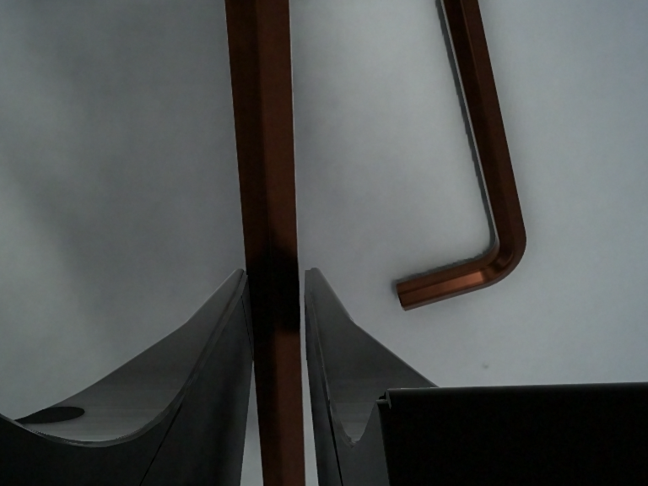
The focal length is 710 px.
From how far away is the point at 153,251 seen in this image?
20.6 centimetres

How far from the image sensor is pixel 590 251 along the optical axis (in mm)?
216

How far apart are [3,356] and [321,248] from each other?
4.21 inches

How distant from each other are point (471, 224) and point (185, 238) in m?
0.083

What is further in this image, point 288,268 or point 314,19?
point 314,19

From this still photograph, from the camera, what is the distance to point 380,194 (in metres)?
0.201

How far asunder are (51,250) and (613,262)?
0.549ft

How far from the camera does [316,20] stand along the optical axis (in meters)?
0.173

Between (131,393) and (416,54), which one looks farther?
(416,54)

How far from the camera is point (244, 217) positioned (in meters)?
0.132

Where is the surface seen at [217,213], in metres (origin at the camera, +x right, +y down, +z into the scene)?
(-0.030, -0.008, 0.201)

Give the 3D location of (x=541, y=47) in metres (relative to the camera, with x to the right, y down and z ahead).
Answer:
(0.055, -0.049, 0.180)

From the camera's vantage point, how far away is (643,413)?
3.1 centimetres

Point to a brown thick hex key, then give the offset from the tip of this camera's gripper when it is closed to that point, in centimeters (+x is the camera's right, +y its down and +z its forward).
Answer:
(251,94), offset (-0.2, -2.8, -2.4)

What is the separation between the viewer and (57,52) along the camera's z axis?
17.3 cm

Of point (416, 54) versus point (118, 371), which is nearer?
point (118, 371)

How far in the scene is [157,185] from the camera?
19.4 centimetres

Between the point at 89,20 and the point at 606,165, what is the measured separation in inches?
5.58
